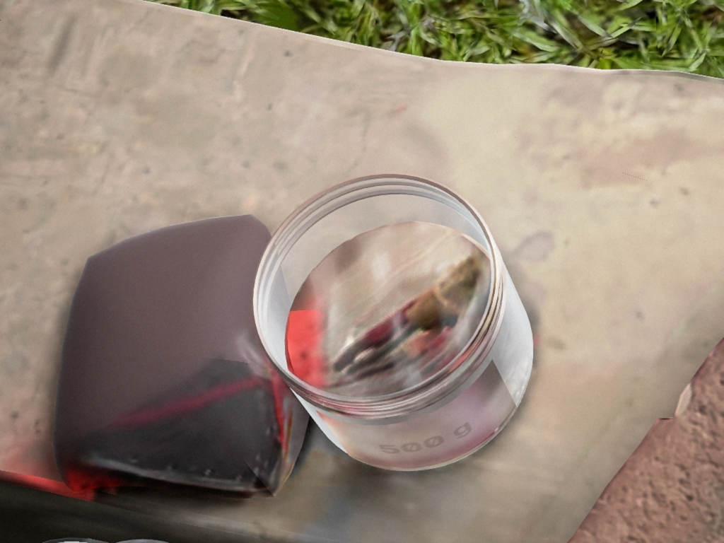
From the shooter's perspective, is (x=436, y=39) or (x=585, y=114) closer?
(x=585, y=114)

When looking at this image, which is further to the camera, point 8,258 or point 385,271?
point 8,258

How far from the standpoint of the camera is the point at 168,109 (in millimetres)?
1081

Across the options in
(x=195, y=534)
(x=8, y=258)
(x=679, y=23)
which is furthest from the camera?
(x=679, y=23)

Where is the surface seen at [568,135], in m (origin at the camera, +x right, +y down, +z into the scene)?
(0.101, -0.067, 1.012)

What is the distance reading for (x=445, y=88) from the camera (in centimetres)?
104.2

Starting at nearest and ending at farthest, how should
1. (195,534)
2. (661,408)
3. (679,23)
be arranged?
(661,408), (195,534), (679,23)

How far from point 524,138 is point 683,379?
0.15 m

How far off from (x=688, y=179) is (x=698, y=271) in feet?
0.16

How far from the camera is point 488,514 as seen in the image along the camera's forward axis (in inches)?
36.94

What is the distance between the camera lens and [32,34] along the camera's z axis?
112.6 cm

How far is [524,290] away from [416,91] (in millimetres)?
129

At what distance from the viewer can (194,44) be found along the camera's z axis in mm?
1095

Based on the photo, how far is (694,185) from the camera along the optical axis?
98.3 cm

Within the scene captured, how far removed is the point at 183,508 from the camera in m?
0.98

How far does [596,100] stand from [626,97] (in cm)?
1.5

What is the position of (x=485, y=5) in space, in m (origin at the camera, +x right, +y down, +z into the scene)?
(0.128, -0.276, 2.145)

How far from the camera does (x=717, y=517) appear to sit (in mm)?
865

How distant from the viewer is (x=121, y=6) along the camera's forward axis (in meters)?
1.12

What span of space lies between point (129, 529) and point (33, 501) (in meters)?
0.05

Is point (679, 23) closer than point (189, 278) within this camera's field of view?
No

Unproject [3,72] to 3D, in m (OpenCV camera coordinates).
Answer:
(-0.194, -0.108, 1.120)

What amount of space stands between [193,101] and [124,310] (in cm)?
13.8
